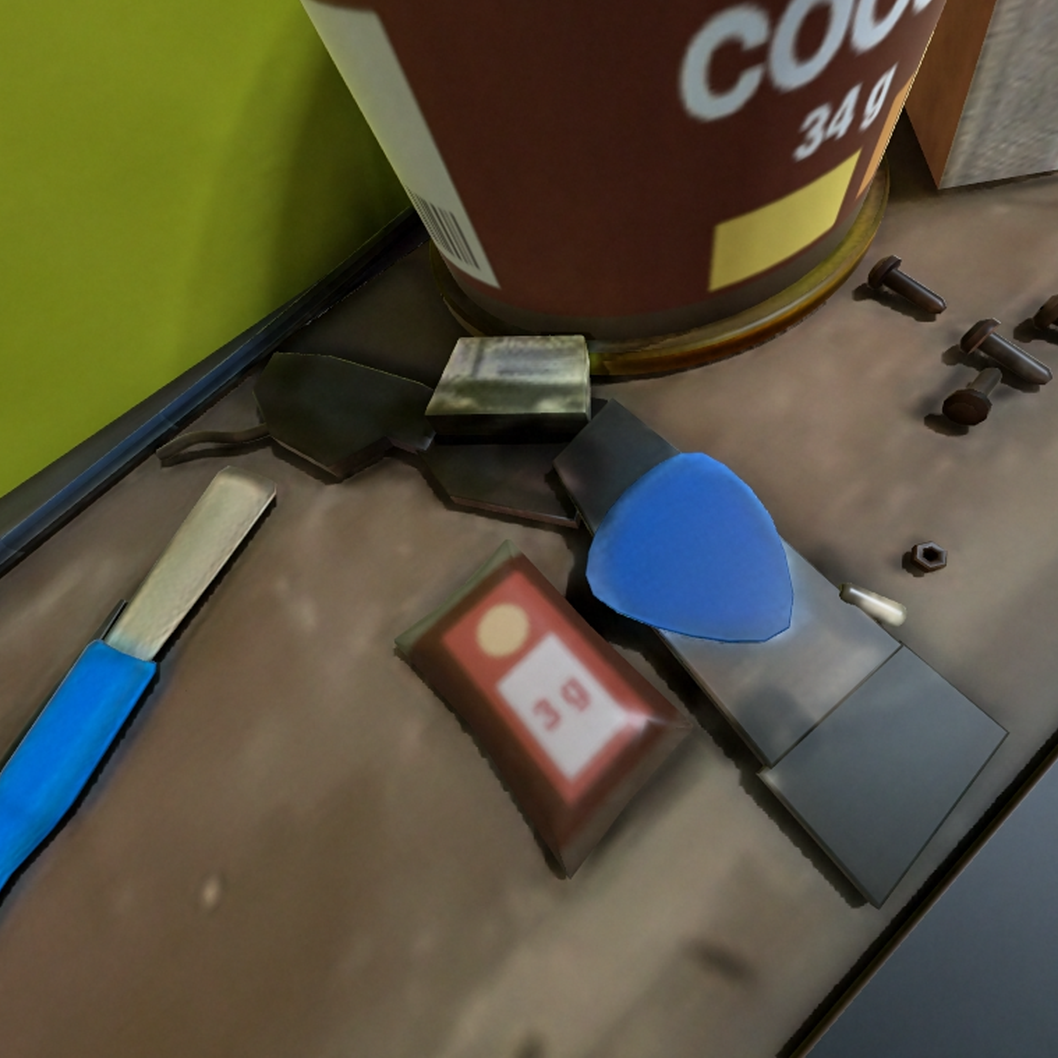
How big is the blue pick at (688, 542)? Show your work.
True span: about 2.7 cm
Edge pixels: (601, 521), (788, 568)
Span in the image = sqrt((788 - 601)^2 + (568 - 521)^2) = 193 px
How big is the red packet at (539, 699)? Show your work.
True span: about 3.8 cm
Edge pixels: (447, 597), (629, 799)
Span in the image = sqrt((629 - 447)^2 + (799 - 597)^2) = 272 px
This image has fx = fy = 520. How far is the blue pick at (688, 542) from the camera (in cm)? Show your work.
Depth = focal length * true span / span in the image = 520 * 2.7 / 193 = 7.3 cm
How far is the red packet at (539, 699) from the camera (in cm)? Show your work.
Depth = focal length * true span / span in the image = 520 * 3.8 / 272 = 7.3 cm
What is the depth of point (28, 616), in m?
0.106
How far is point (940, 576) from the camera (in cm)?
7.4
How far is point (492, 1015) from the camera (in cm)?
6.2
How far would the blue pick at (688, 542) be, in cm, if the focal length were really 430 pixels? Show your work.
Depth = focal length * true span / span in the image = 430 * 2.7 / 193 = 6.0 cm
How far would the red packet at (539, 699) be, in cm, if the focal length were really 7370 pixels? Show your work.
Depth = focal length * true span / span in the image = 7370 * 3.8 / 272 = 103.0 cm
